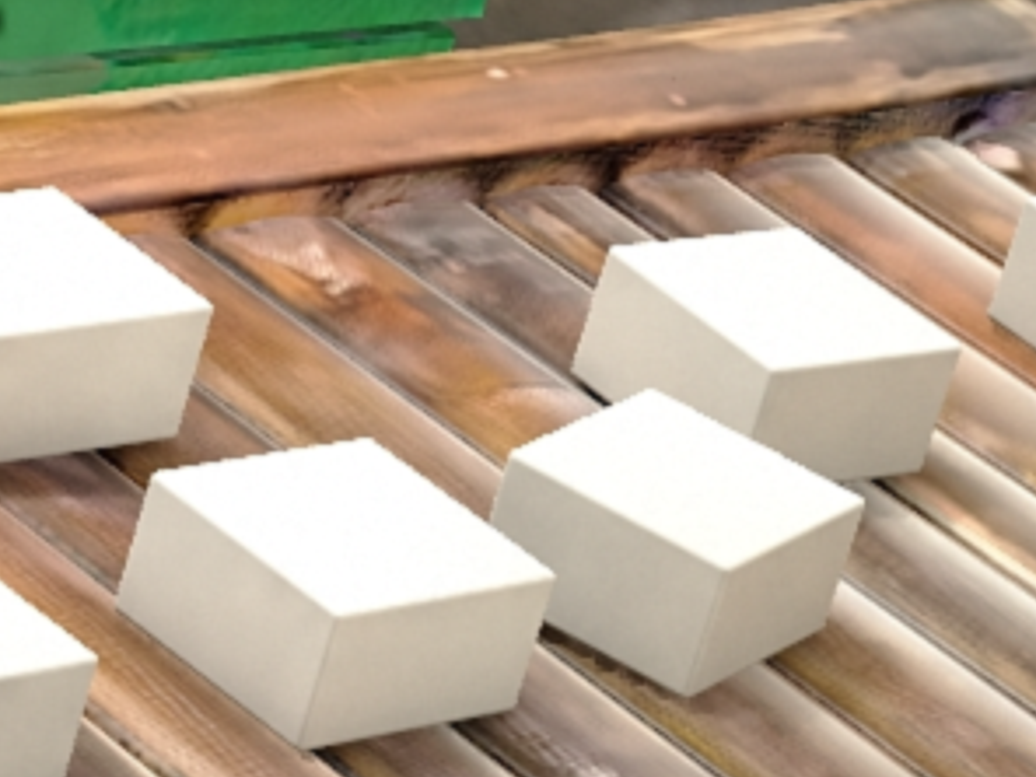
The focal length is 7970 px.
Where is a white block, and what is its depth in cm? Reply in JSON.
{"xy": [330, 561], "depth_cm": 127.1}
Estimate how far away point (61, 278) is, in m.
1.341
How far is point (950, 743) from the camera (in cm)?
133.2
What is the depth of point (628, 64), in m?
1.530
